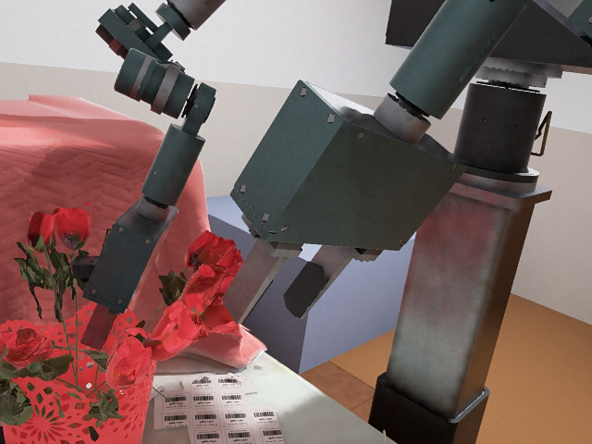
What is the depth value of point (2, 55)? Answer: 197.0 centimetres
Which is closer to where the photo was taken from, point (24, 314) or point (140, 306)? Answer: point (24, 314)
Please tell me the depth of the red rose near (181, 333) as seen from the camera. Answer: 42.8 centimetres
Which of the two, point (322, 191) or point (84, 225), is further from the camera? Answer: point (84, 225)
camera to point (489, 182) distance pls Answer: 68.4 centimetres
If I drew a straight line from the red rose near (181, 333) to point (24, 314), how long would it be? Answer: 34.1 centimetres
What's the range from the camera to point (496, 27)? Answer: 29.5 centimetres
